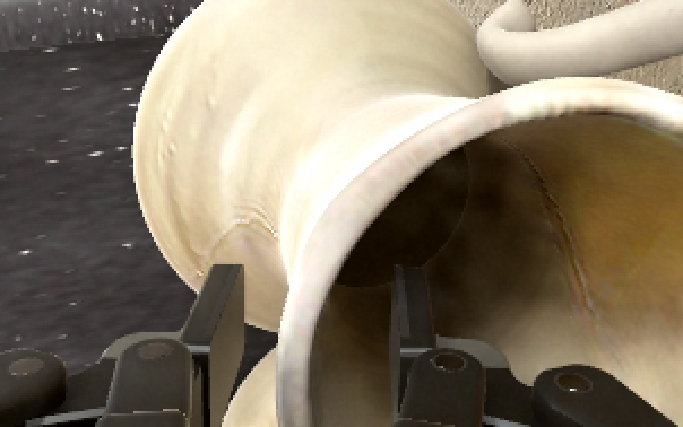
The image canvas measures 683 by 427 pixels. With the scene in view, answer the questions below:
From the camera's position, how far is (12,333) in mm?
386

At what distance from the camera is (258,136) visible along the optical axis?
0.818 feet

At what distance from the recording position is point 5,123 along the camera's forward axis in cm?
34.9

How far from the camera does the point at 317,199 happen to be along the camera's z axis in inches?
7.14

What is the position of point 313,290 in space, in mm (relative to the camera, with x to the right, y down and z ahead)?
(-5, 13, 137)

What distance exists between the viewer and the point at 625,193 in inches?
7.37

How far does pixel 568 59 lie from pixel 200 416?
0.569 ft

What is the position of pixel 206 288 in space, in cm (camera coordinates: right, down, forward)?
(-2.7, 1.4, 15.3)

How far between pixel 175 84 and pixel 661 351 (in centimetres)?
18.1

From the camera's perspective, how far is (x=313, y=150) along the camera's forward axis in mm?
219

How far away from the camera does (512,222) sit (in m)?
0.241

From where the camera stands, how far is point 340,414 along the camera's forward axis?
17.2cm

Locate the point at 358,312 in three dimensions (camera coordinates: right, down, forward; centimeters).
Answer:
(0.5, 3.0, 23.9)

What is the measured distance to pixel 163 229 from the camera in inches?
11.35

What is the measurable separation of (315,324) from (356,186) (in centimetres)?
2.7
